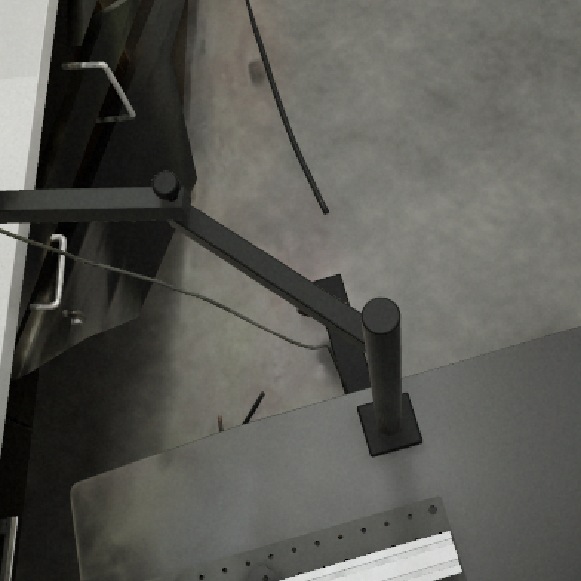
Relative to the camera, the spot at pixel <160, 21> sits at a depth of 171 cm.
The distance from the camera to the spot at pixel <426, 340> comes out to 177 cm.
Of the spot at pixel <307, 479> and the spot at pixel <448, 62>, the more distant from the viewpoint is the spot at pixel <448, 62>.
From where the picture was taken, the spot at pixel <120, 402> is about 181 cm away.
From the camera's viewpoint, the closer of the spot at pixel <392, 317> and the spot at pixel <144, 64> is the spot at pixel <392, 317>.
